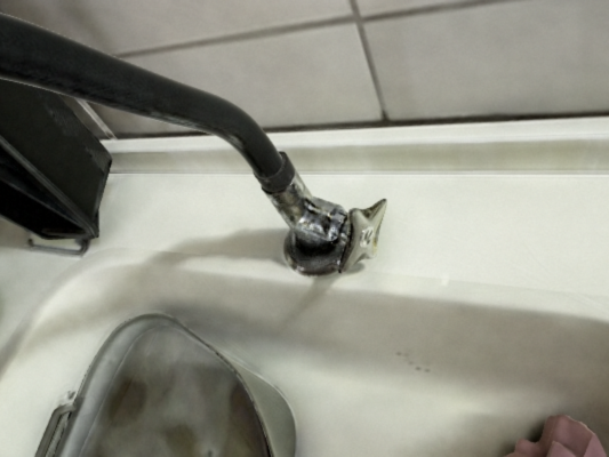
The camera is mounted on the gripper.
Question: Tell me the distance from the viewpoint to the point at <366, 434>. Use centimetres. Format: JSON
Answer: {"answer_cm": 33.2}

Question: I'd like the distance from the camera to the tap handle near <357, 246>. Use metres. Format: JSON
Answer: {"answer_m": 0.260}

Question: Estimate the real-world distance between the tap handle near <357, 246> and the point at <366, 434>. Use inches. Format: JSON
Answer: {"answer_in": 6.2}

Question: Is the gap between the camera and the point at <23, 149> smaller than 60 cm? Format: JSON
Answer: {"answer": true}

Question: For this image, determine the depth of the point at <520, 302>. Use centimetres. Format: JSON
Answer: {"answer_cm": 25.5}

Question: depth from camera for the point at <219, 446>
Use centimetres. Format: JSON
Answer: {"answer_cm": 31.6}

